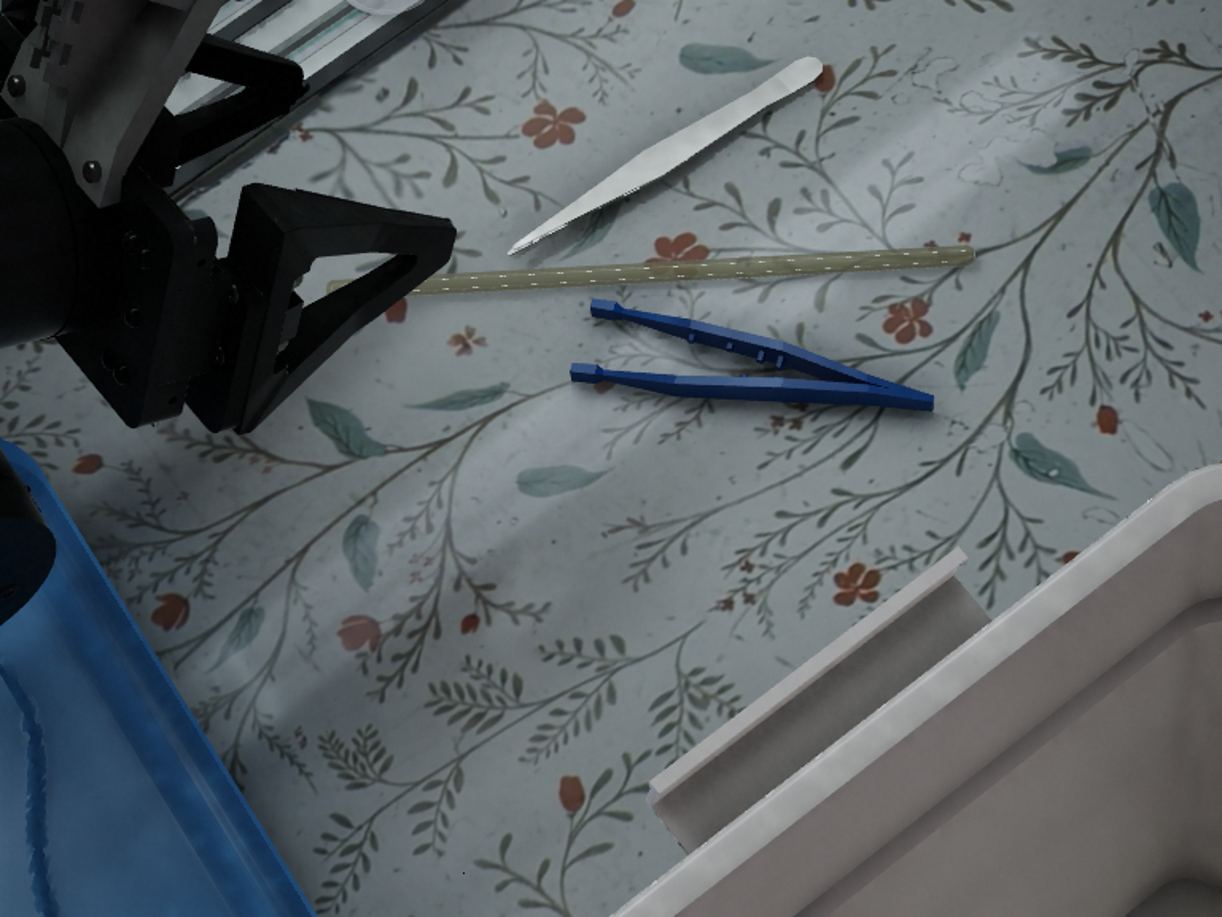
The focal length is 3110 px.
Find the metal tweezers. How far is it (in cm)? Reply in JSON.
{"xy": [734, 113], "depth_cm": 96.6}
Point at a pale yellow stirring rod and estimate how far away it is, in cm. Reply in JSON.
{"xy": [952, 252], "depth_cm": 93.4}
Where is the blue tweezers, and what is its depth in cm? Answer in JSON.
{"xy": [839, 384], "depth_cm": 91.3}
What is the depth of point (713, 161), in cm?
96.3
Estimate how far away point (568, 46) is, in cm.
98.8
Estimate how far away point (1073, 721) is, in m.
0.73
